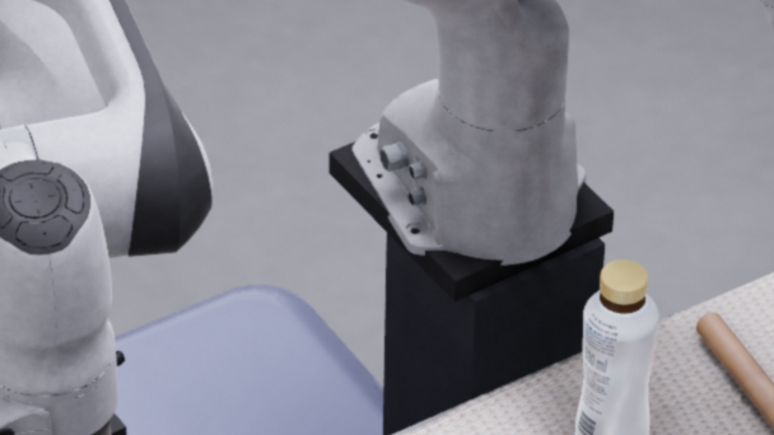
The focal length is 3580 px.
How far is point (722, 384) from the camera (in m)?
3.05
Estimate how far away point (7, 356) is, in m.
2.27
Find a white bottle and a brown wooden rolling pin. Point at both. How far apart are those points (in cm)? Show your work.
White bottle: pixel (623, 426), depth ≈ 292.9 cm
Brown wooden rolling pin: pixel (744, 369), depth ≈ 302.7 cm
Gap in the image plane ≈ 11.6 cm
Depth gap = 302.7 − 292.9 = 9.8 cm
Total distance = √(gap in the image plane² + depth gap²) = √(11.6² + 9.8²) = 15.2 cm
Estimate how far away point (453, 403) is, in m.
3.24
